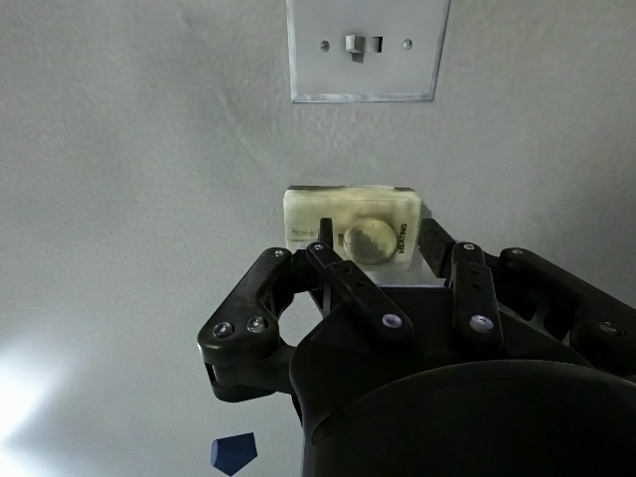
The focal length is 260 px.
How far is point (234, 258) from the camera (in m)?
0.28
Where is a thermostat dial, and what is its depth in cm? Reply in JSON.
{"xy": [364, 234], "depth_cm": 20.9}
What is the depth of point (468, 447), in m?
0.03
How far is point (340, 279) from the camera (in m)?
0.09
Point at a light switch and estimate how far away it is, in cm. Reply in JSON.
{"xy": [355, 44], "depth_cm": 17.7}
